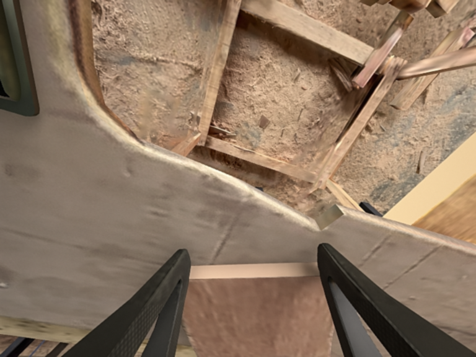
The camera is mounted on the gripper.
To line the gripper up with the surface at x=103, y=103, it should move 6.6 cm left and 7.8 cm up.
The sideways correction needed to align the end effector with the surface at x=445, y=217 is 14.8 cm right.
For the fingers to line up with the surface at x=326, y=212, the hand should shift 4.2 cm right.
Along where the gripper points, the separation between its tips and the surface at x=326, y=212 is 1.2 cm.
